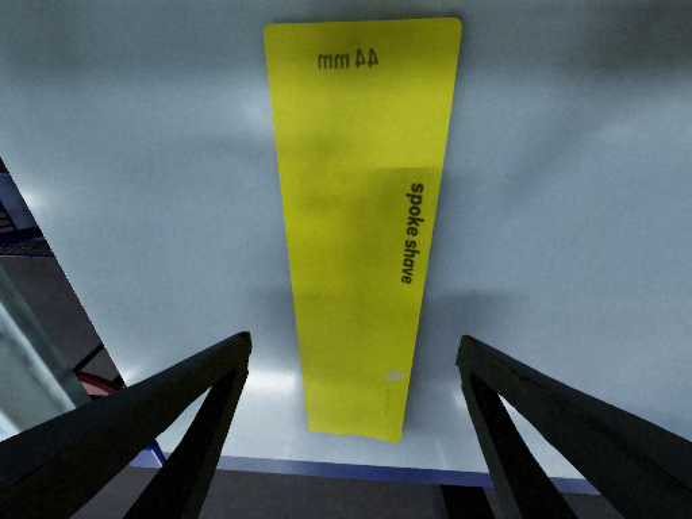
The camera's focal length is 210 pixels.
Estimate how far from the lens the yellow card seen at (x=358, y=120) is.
around 3.6 in
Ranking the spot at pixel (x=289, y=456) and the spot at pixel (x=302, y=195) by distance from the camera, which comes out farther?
the spot at pixel (x=289, y=456)
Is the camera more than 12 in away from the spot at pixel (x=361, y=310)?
no
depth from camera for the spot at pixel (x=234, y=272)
around 4.9 in
